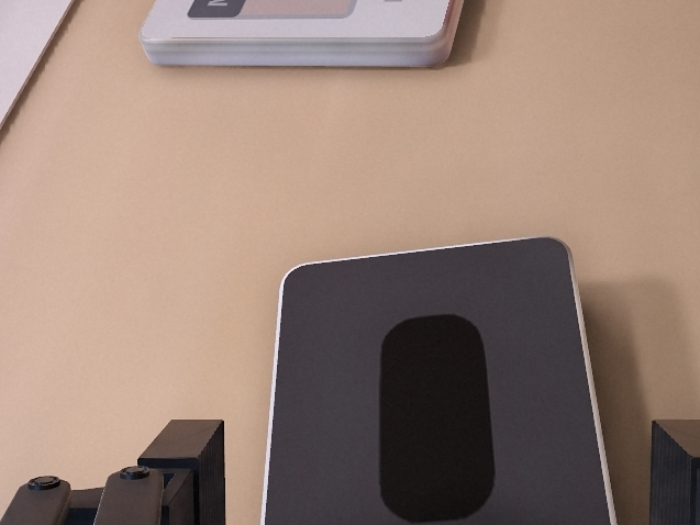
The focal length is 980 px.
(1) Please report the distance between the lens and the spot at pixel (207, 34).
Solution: Approximately 0.272 m.
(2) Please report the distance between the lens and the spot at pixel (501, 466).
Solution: Approximately 0.163 m.
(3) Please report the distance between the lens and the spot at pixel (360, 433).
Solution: Approximately 0.173 m.
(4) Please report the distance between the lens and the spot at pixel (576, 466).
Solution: Approximately 0.160 m.
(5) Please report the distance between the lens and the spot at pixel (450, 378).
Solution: Approximately 0.176 m.
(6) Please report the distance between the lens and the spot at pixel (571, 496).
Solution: Approximately 0.157 m.
